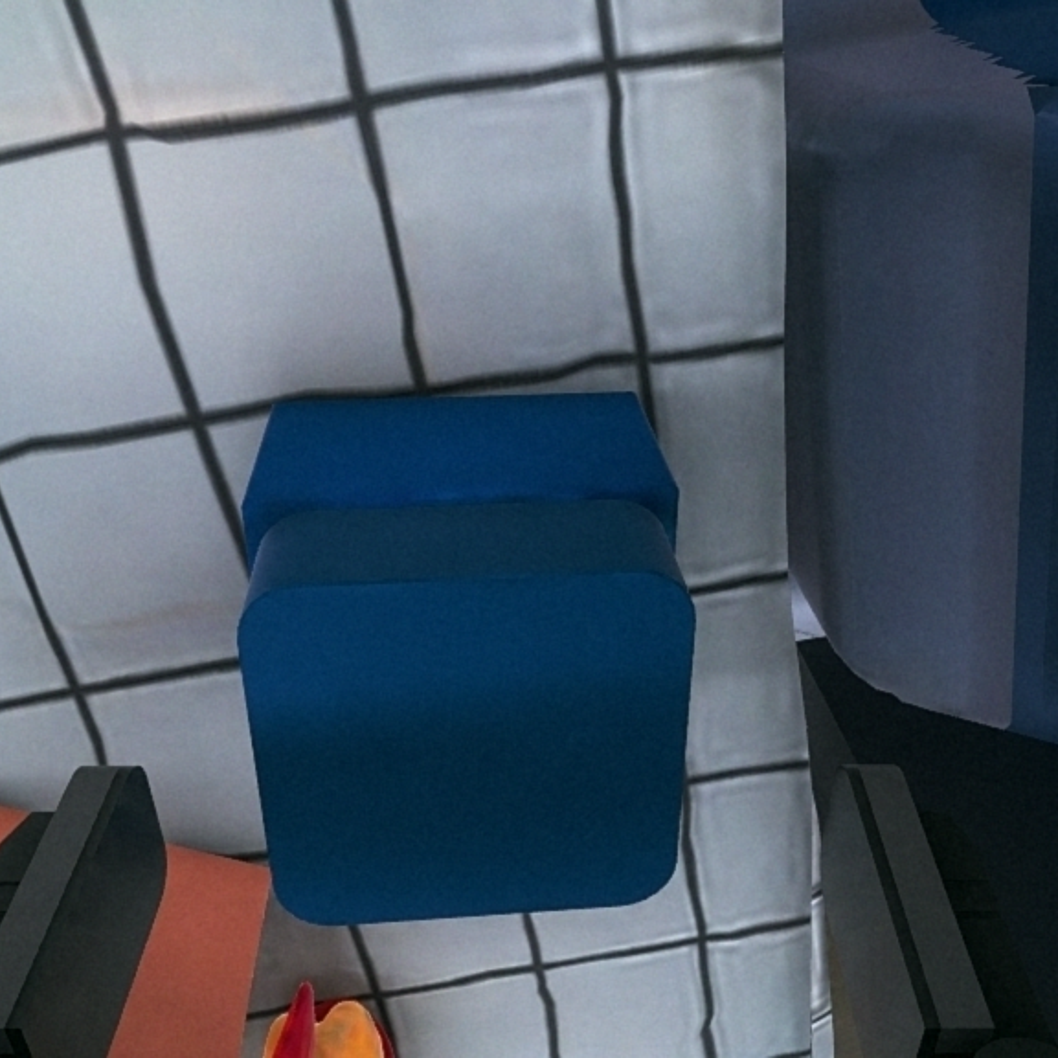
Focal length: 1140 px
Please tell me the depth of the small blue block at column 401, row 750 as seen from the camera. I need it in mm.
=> 153 mm.
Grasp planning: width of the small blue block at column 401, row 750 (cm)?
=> 5.8 cm.
